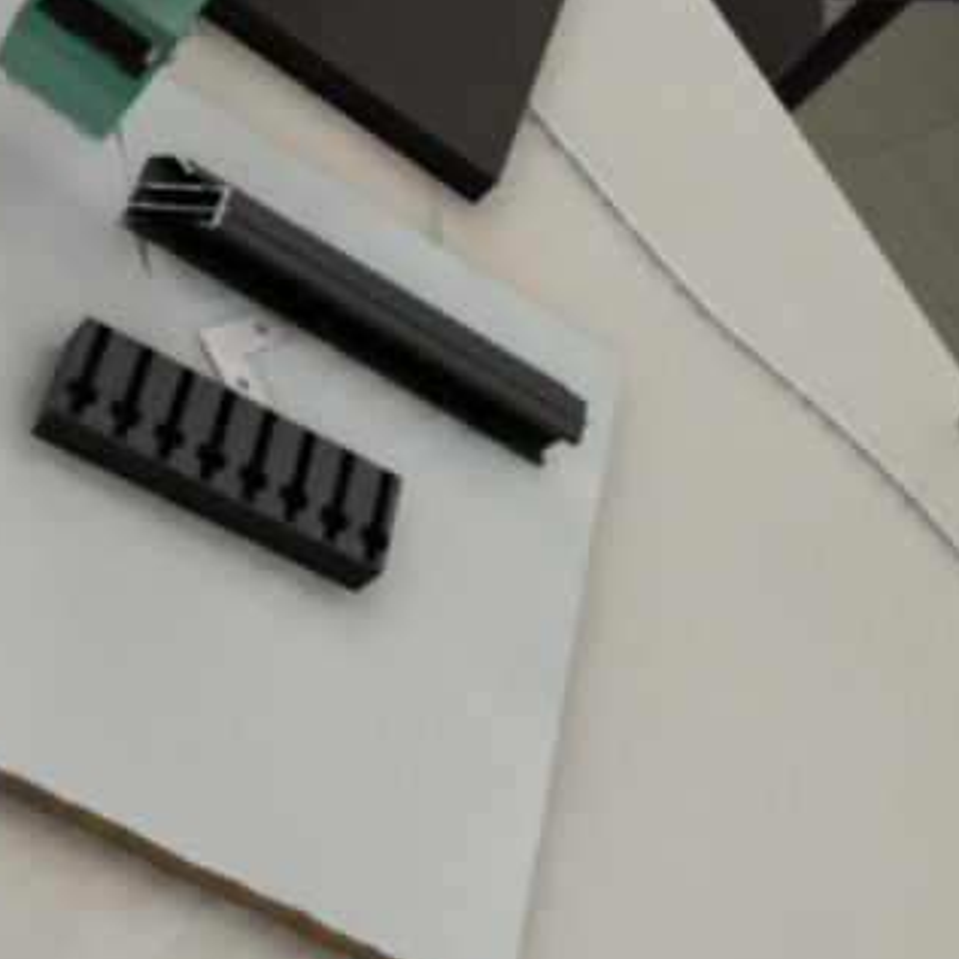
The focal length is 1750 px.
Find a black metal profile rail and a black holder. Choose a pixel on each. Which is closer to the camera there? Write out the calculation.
Black metal profile rail: pixel (444, 350), depth ≈ 59.5 cm
Black holder: pixel (104, 389), depth ≈ 52.7 cm
Comparison: 52.7 < 59.5
Closer: black holder
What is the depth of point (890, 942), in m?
0.629
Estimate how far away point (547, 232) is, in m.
0.720
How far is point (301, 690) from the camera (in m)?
0.533
